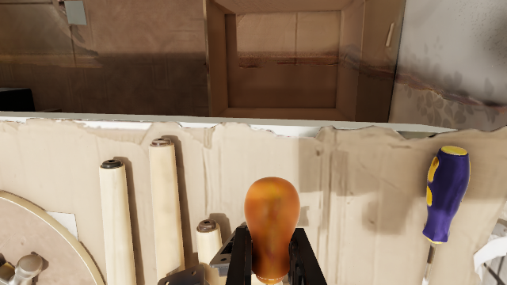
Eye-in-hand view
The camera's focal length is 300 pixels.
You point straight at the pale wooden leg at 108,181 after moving 150 mm left and 9 mm up.
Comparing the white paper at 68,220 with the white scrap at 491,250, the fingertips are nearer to the white scrap.
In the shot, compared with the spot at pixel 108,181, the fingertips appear lower.
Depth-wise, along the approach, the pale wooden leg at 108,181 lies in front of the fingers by 111 mm.
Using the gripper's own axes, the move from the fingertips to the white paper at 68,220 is 218 mm left, 49 mm down and 148 mm forward.
